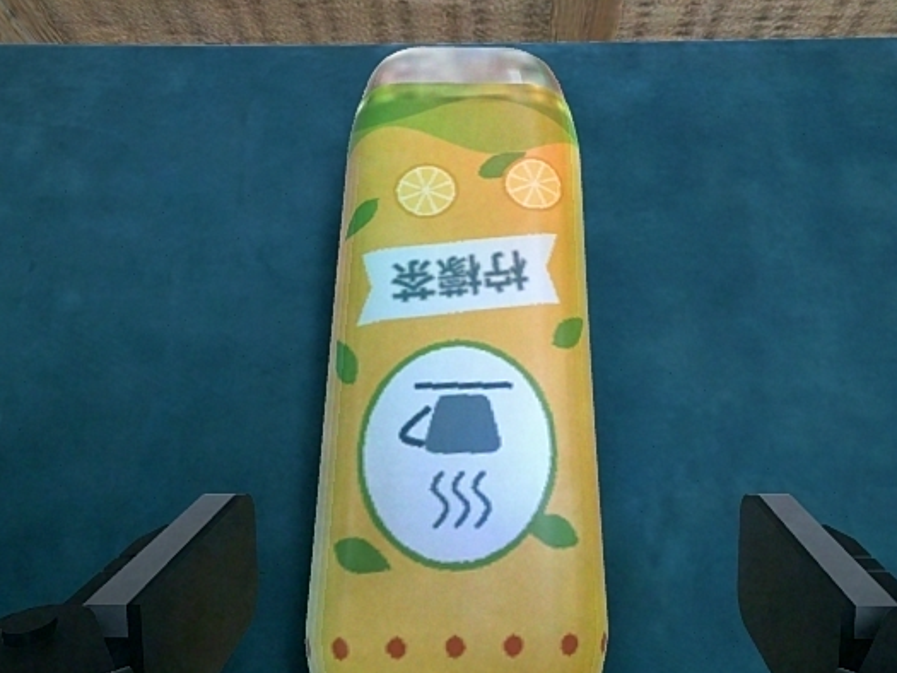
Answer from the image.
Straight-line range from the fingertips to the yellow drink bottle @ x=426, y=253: 6.6cm.
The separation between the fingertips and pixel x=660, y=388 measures 10.2cm.
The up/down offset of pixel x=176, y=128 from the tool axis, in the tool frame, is 8.3cm up.
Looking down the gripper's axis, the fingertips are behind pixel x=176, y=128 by 13.2cm.
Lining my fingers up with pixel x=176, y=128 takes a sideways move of 11.0cm left.
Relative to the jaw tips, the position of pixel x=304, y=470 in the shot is higher.
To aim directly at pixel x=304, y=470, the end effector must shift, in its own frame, down.
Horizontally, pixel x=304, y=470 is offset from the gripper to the left.
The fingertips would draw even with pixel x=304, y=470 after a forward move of 7.7cm.
